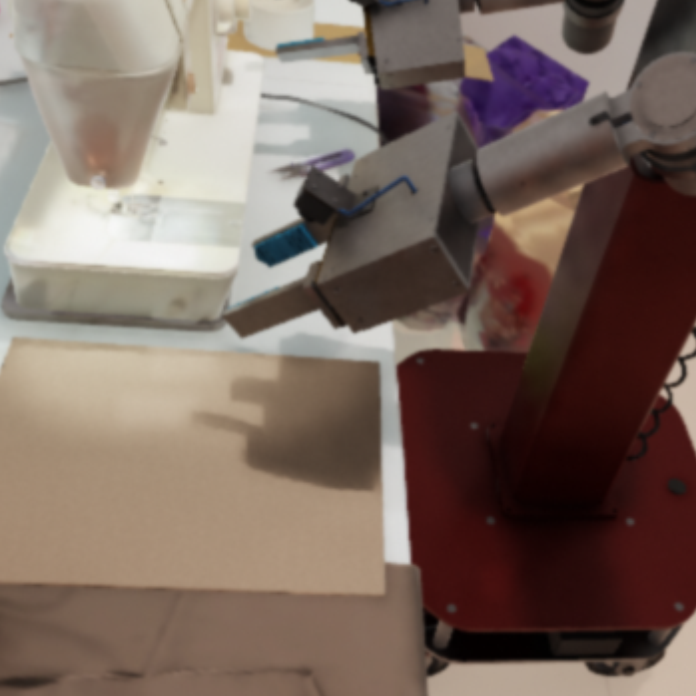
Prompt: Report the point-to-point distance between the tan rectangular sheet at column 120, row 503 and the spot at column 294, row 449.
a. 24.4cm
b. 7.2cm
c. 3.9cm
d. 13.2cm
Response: d

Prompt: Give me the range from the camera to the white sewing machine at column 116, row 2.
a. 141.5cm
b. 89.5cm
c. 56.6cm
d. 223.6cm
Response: c

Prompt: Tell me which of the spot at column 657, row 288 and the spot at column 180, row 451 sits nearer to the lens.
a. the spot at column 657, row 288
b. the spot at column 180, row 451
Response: b

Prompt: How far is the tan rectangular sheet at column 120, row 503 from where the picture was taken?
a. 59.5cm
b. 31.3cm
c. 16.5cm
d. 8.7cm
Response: a

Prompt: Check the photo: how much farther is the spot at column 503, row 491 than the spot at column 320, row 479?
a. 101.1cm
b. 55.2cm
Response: b

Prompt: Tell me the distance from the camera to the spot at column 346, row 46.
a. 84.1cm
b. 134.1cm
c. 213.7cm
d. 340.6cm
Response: a

